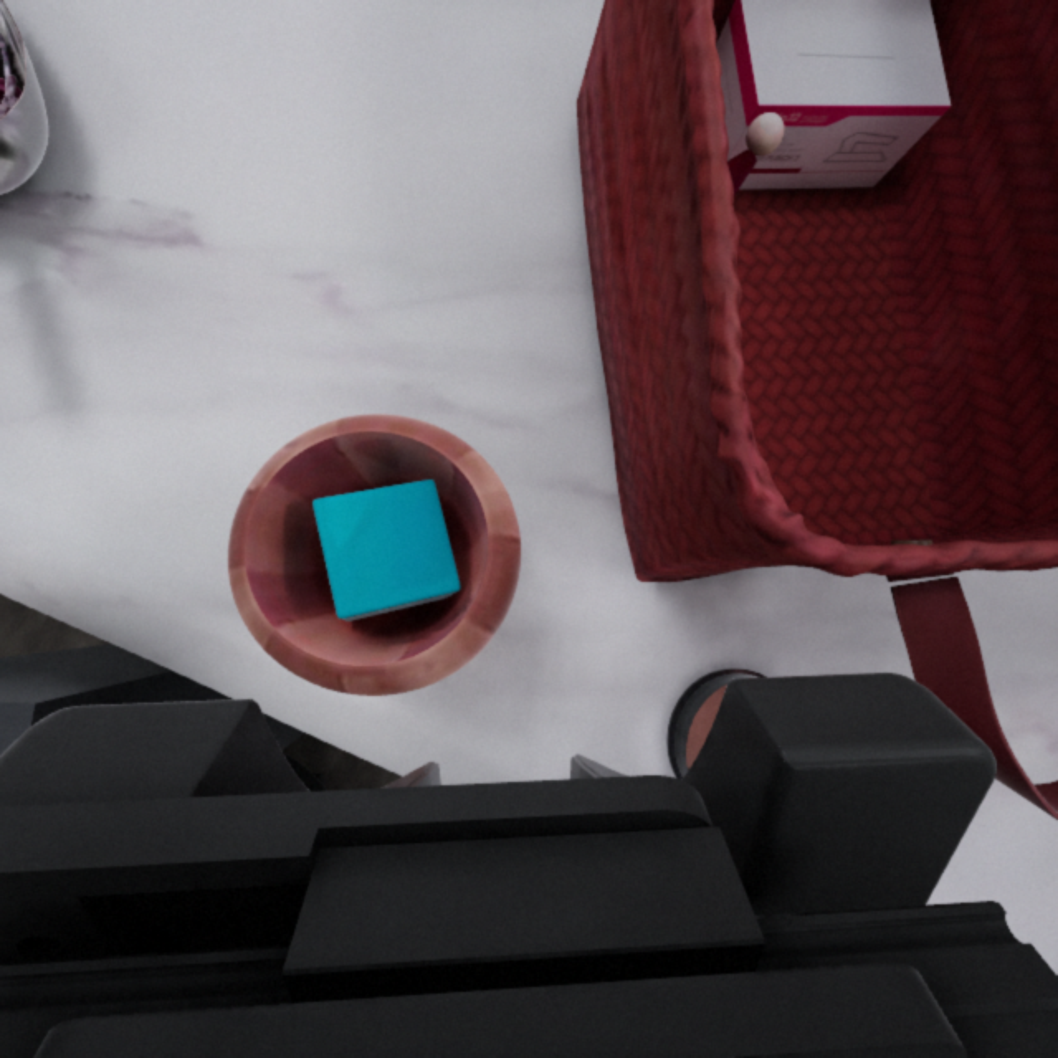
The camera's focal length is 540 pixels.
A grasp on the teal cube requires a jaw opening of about 1.5 inches.
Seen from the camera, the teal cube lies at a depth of 6.7 inches.
